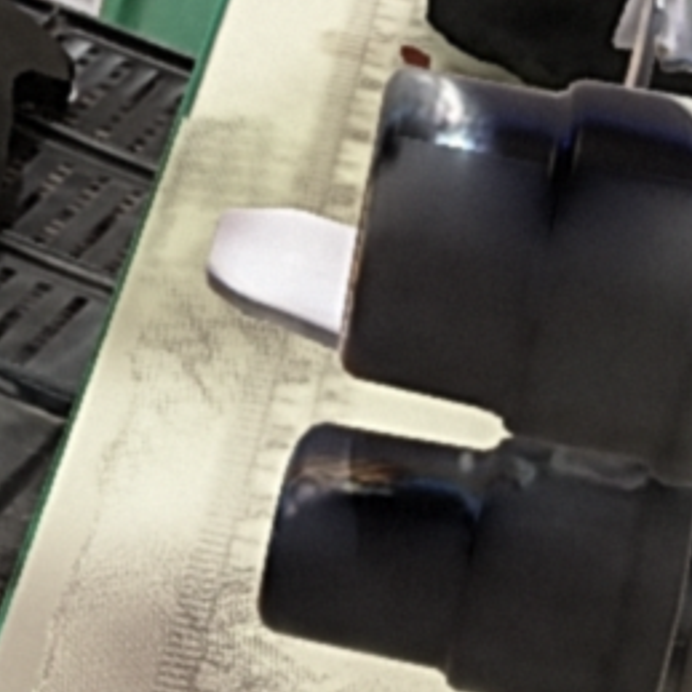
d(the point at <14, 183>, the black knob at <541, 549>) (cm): 81.9
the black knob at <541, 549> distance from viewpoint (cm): 26.6
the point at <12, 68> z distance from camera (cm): 106.5
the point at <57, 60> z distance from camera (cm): 109.3
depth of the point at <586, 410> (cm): 25.3
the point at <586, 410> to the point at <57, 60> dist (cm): 85.3
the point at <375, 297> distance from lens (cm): 25.2
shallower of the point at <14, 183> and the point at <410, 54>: point at <410, 54>
